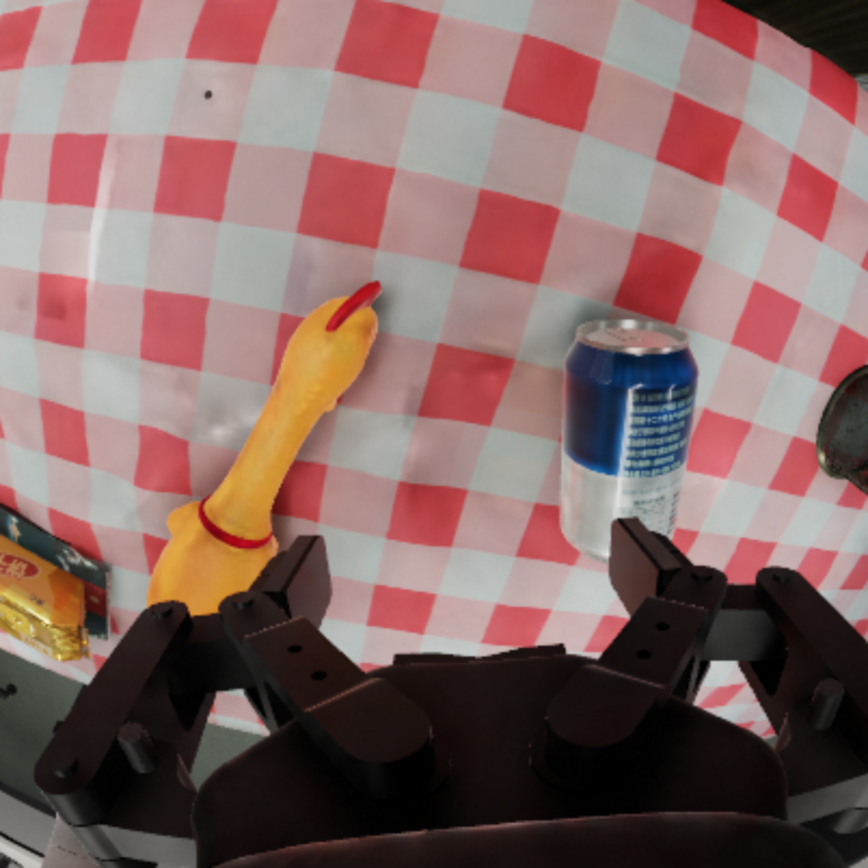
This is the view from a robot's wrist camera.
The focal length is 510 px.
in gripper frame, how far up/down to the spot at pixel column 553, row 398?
0.030 m up

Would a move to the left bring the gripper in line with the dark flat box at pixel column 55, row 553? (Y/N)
Y

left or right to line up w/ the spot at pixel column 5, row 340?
left

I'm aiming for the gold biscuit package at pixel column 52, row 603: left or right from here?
left

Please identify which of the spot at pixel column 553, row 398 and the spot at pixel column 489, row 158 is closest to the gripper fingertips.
the spot at pixel column 553, row 398

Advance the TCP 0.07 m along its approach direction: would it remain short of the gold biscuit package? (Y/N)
Y

